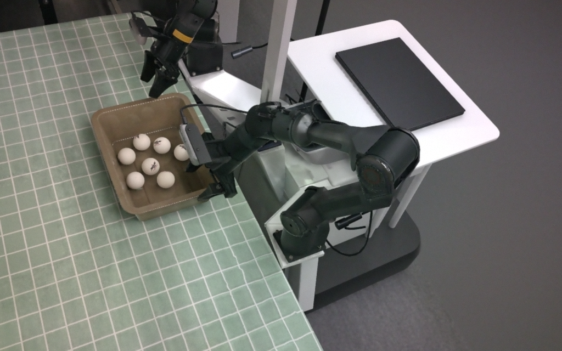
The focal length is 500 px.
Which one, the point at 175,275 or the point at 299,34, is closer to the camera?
the point at 175,275

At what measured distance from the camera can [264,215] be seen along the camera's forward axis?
1599mm

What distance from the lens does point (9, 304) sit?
95.7cm

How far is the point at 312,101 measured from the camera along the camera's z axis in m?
1.393

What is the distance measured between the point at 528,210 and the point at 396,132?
1745mm

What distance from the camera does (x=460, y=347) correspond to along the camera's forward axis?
1.801 metres

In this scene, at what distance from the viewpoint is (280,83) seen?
43.36 inches

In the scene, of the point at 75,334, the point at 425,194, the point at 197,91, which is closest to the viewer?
the point at 75,334

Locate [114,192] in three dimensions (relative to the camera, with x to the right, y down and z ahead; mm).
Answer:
(-379, 38, 1132)

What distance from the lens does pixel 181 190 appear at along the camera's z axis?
1.160m

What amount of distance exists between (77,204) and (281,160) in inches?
20.04

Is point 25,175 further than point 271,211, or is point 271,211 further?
point 271,211

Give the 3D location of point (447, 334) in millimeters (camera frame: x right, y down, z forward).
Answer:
(613, 587, 1824)

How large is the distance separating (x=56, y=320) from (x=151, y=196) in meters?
0.326

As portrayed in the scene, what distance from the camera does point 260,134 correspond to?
34.60 inches

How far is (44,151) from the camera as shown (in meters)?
1.172

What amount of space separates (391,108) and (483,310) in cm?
103.9
